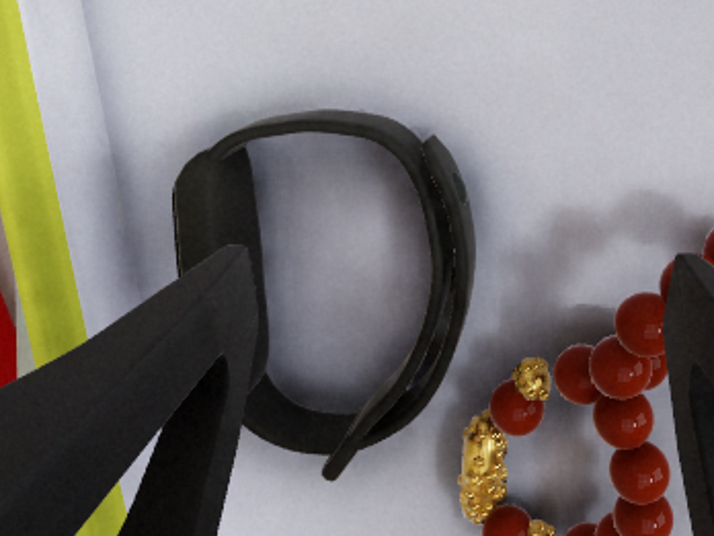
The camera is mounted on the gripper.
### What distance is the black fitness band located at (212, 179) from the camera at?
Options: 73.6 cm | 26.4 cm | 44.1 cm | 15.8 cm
15.8 cm

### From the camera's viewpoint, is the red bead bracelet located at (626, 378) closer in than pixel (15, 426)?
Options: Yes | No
No

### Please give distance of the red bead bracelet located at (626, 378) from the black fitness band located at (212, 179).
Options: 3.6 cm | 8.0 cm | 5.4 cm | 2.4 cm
8.0 cm

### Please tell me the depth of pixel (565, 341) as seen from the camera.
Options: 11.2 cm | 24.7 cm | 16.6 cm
16.6 cm

